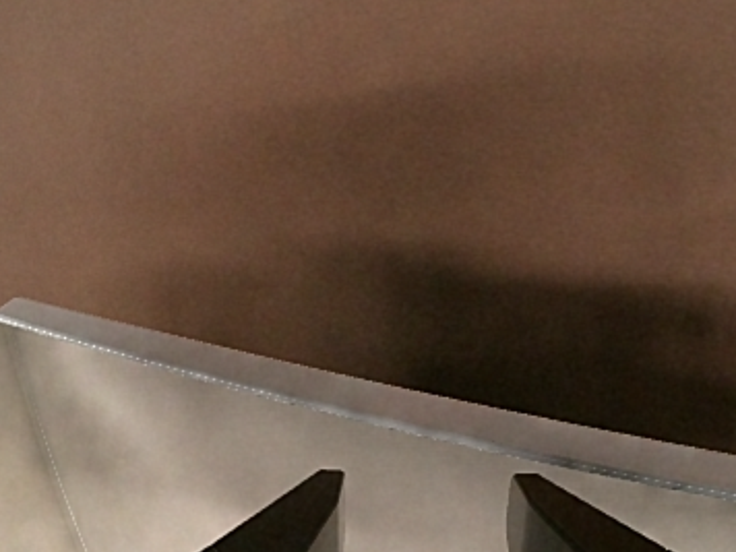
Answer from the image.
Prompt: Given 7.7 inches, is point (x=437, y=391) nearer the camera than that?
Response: No

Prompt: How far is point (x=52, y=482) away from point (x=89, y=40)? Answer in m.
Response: 0.17 meters

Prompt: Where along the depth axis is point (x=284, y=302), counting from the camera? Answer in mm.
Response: 265 millimeters

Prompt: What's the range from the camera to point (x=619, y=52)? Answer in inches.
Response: 7 inches

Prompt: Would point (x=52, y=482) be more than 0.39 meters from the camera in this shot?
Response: No

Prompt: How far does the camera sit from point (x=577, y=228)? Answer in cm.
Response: 20 centimeters

